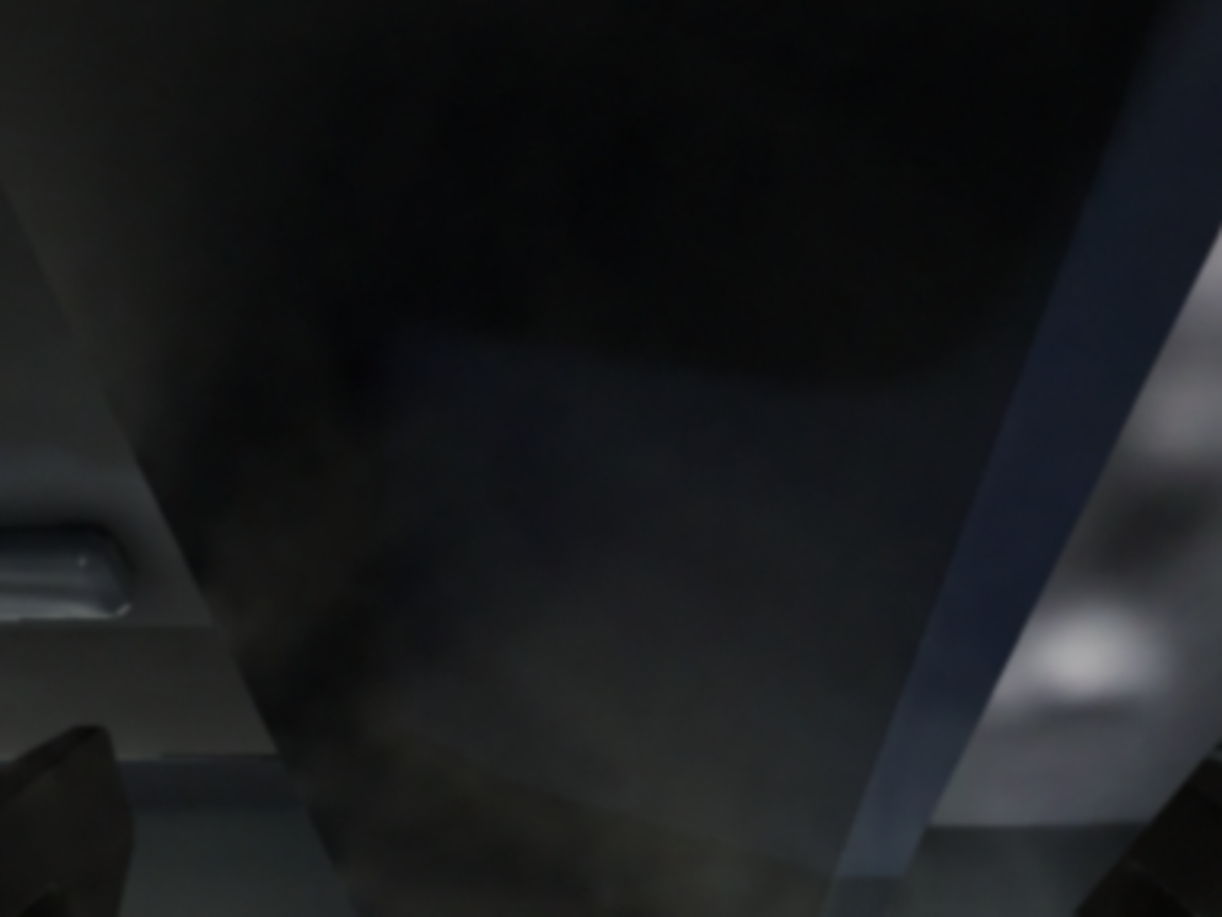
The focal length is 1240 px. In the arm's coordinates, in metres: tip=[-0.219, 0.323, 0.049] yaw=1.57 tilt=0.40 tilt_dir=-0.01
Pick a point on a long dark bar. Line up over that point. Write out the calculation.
Long dark bar: at (14, 561)
Spot straight below the gripper: (592, 404)
Offset right in the picture ≈ -0.167 m
Offset up in the picture ≈ -0.182 m
Picture right, in the arm's axes = (cos(yaw), sin(yaw)) = (cos(1.57), sin(1.57)) = (0.001, 1.000)
Picture up, in the arm's axes = (-sin(yaw), cos(yaw)) = (-1.000, 0.001)
Move = offset right · picture right + offset up · picture up = -0.167 · (0.001, 1.000) + (-0.182) · (-1.000, 0.001) = (0.182, -0.167) m
New position = tip + move = (-0.219, 0.323) + (0.182, -0.167) = (-0.037, 0.156) m
Distance to move = √(0.182² + (-0.167)²) = 0.247 m
Lined up before moving (within 0.02 m)? 0.247 ≥ 0.02, so no
